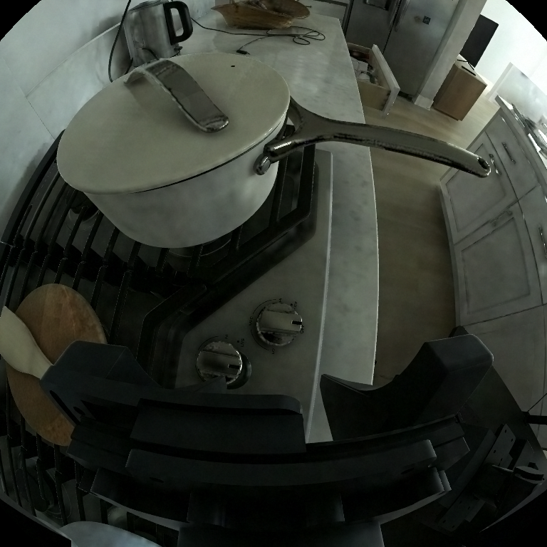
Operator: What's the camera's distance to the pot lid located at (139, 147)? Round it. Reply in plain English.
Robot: About 13 cm.
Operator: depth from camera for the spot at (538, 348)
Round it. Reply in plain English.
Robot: It's about 55 cm away.
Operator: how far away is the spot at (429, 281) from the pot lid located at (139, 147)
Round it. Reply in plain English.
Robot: About 160 cm.
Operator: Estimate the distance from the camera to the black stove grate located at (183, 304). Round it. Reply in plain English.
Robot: Looks like 22 cm.
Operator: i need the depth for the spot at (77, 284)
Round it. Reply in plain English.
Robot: 21 cm from the camera.
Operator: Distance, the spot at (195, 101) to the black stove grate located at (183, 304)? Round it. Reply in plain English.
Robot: I'd say 17 cm.
